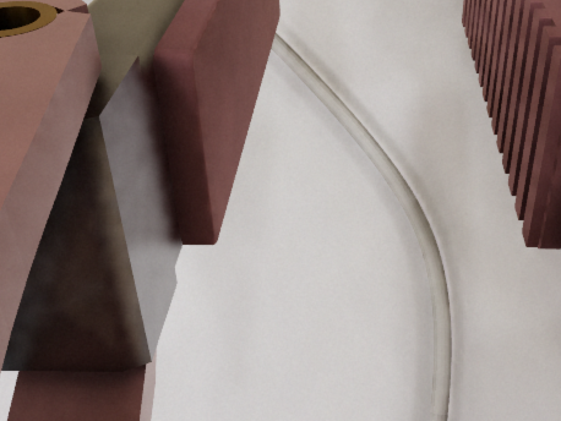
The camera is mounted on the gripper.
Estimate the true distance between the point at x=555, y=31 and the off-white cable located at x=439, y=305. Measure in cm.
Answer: 7.9 centimeters
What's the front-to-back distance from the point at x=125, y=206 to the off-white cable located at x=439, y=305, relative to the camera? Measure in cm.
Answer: 7.8 centimeters
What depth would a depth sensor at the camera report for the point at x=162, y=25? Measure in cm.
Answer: 5.9 centimeters
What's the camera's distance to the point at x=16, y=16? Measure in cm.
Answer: 4.8 centimeters
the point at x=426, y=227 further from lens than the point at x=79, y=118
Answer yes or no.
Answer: yes
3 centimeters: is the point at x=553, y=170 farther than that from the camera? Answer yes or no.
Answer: yes
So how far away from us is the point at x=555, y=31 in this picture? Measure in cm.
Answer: 5.6 centimeters
